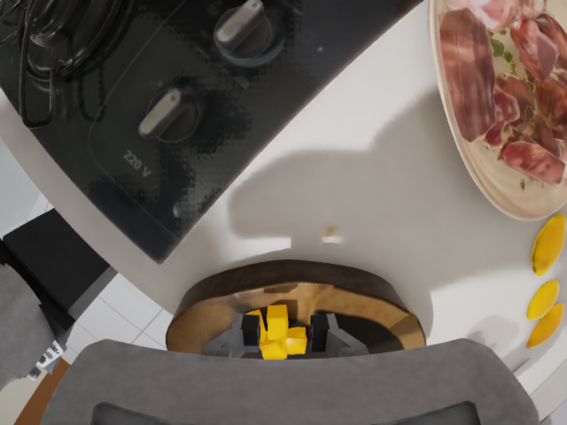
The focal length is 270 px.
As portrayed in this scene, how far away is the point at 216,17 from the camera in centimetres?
14.5

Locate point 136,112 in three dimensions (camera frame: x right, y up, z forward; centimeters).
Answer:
(-10.8, 7.4, 16.6)

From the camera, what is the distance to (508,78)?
0.472 feet

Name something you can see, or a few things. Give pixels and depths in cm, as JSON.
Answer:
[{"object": "orange-yellow mango slice", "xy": [548, 320], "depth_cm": 25.8}, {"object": "hob grate", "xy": [22, 94], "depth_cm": 10.6}, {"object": "hob knob", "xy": [233, 27], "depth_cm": 12.2}, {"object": "yellow mango cube", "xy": [276, 328], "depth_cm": 17.3}]

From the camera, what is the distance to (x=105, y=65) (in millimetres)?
152

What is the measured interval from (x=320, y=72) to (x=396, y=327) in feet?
0.677

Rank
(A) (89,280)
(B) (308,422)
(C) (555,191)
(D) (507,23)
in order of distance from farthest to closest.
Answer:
1. (A) (89,280)
2. (C) (555,191)
3. (D) (507,23)
4. (B) (308,422)

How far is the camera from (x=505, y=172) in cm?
17.7

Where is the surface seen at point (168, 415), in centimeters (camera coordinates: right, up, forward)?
(-4.0, -7.2, 6.8)

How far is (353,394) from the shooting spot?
0.265ft

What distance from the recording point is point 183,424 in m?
0.066

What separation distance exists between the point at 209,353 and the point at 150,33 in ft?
0.695

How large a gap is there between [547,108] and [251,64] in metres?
0.252

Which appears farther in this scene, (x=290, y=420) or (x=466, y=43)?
(x=466, y=43)

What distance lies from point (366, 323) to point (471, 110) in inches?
6.90

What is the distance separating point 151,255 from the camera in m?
0.204

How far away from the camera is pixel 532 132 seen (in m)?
0.149

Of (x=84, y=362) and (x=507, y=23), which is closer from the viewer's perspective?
(x=84, y=362)
